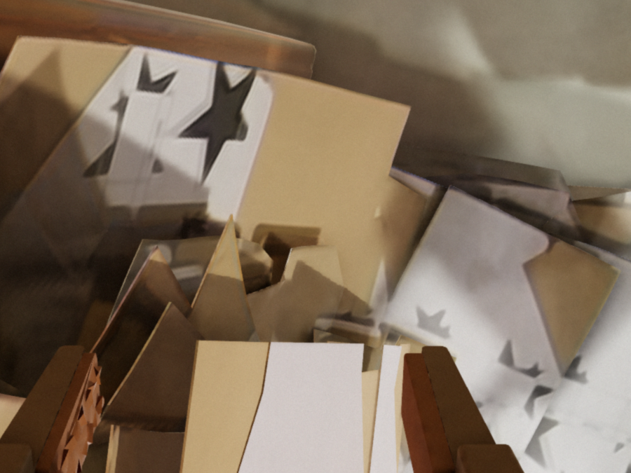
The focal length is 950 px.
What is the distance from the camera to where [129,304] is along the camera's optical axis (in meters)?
0.213

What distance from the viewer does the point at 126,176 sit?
1.288ft

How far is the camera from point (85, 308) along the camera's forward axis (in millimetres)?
384

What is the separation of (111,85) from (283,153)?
15.1cm

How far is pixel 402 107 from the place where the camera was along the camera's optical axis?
22.18 inches

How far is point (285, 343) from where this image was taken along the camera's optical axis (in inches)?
10.00

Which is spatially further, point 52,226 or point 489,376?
point 489,376

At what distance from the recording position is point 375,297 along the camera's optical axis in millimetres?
605

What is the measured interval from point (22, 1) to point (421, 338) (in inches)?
15.01

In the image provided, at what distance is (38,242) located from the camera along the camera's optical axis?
346 mm

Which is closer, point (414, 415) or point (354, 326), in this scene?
point (414, 415)

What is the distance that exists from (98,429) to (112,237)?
19.9 centimetres

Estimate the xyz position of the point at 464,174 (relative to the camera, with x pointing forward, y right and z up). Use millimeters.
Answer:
(656, 102, 42)

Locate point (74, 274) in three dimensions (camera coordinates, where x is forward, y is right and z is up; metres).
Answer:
(0.373, -0.095, -0.015)

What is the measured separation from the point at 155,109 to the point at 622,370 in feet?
1.412

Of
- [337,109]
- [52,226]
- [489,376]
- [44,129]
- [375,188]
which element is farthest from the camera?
[489,376]

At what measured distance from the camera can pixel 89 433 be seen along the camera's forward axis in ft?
0.497

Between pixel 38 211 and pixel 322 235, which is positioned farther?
pixel 322 235

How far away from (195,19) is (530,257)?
0.273m

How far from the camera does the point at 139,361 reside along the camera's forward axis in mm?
205

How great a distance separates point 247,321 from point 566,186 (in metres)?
0.509

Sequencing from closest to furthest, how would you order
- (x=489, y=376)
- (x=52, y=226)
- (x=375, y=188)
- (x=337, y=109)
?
(x=52, y=226) → (x=337, y=109) → (x=375, y=188) → (x=489, y=376)

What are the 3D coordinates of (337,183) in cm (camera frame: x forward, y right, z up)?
(54.2, 1.3, 3.0)
